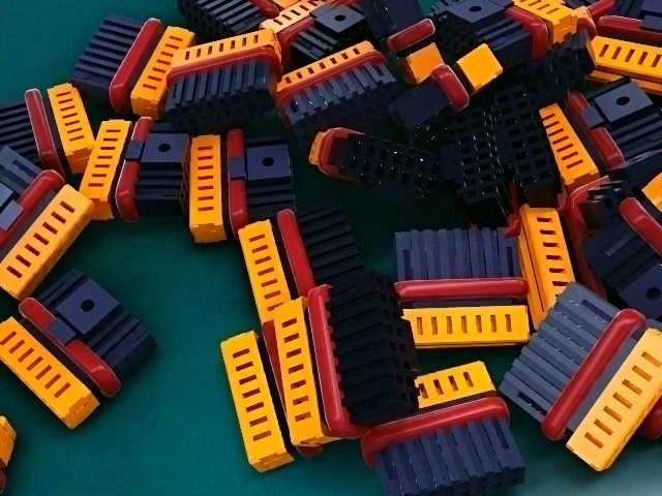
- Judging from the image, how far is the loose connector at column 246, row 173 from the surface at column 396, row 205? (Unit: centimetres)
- Approx. 5 centimeters.
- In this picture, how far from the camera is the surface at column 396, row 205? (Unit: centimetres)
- Approx. 24 centimeters.
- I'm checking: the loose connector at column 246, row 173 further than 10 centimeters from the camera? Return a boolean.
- True
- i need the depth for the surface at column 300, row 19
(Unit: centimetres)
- Approx. 27 centimeters.
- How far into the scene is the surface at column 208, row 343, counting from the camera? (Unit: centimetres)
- Approx. 22 centimeters.
